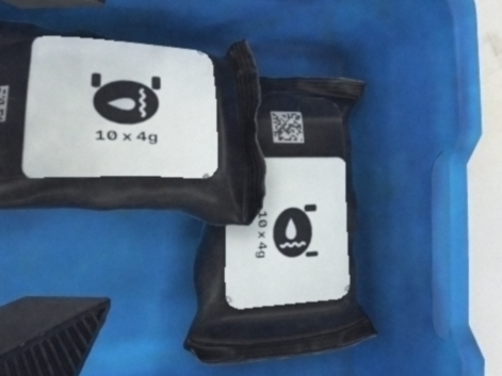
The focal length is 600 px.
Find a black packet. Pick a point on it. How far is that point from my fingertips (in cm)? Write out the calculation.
Where the fingertips would meet: at (91, 152), depth ≈ 19.0 cm
Black packet: at (96, 127), depth ≈ 21.2 cm
Ahead = object depth − fingertip depth = 21.2 − 19.0 = 2.2 cm
Right of the fingertips ≈ -0.7 cm
Down from the fingertips ≈ -0.9 cm
Total distance = √(ahead² + right² + down²) = √(2.2² + (-0.7)² + (-0.9)²) = 2.5 cm
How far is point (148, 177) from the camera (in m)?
0.214
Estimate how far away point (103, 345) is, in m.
0.265
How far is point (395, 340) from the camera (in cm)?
27.3
